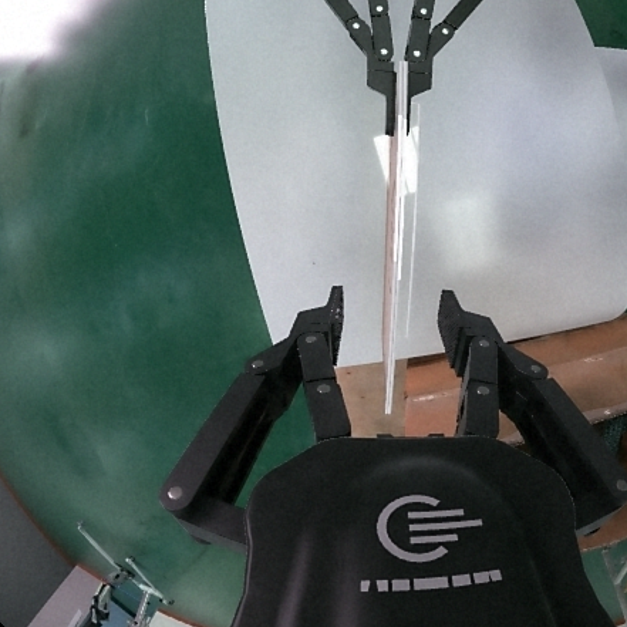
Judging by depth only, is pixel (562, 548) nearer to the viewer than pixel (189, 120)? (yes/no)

Yes

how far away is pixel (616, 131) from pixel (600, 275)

22.1 cm

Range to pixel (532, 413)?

9.0 cm

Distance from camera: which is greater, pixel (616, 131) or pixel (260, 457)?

Pixel (260, 457)

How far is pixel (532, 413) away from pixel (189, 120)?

152.9 cm

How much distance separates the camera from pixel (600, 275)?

34.9 cm

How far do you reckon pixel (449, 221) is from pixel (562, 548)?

41.9 cm

